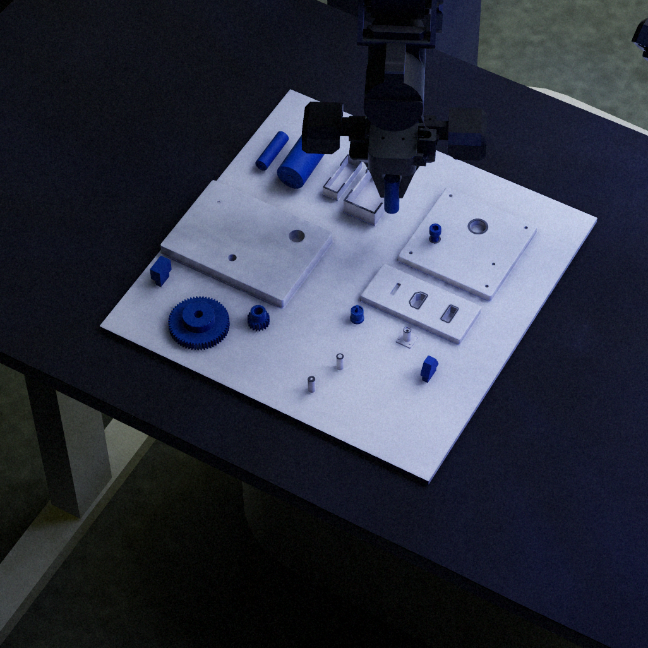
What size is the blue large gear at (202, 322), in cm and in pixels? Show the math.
Physical span ~ 6.2 cm
Opposite edges: (169, 329), (229, 317)
Span in the image = sqrt((229 - 169)**2 + (329 - 317)**2) = 61 px
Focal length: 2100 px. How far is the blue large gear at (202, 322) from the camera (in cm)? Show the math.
Depth = focal length * physical span / span in the image = 2100 * 6.2 / 61 = 213.4 cm
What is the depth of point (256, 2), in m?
2.462
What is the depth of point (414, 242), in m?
2.217
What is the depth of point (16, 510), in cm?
302.2
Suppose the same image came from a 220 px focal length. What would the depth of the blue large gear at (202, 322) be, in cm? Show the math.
Depth = focal length * physical span / span in the image = 220 * 6.2 / 61 = 22.4 cm
